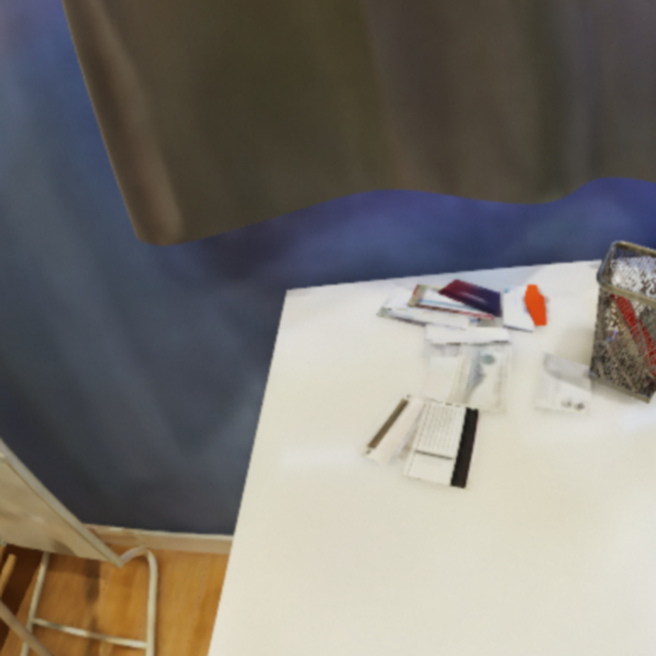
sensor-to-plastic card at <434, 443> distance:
35.9 cm
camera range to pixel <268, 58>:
37.8 cm
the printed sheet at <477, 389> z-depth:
40.3 cm
